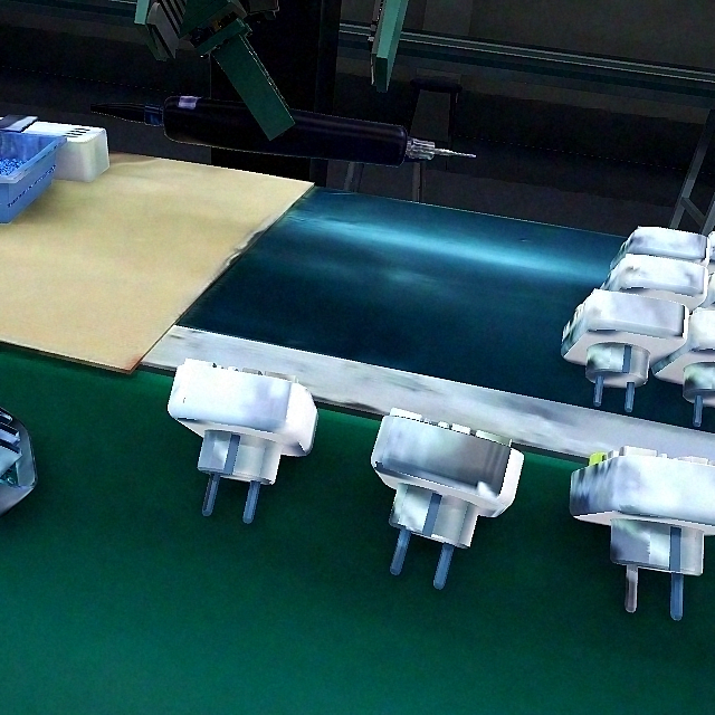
the black power screwdriver @ <320, 132> range from camera (cm) = 52.5
estimated depth of the blue tray @ <21, 144> (cm) = 62.1
the spot at <54, 407> z distance from camera (cm) = 34.8
depth at the flat beige board @ <149, 266> (cm) = 49.8
distance from camera to the spot at <43, 654> (cm) = 22.7
est. distance the flat beige board @ <149, 266> to the black power screwdriver @ <320, 132> (cm) = 17.5
the spot at <161, 556> vs the spot at <37, 280> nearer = spot at <161, 556>
distance camera to the spot at <631, 664> (cm) = 25.0
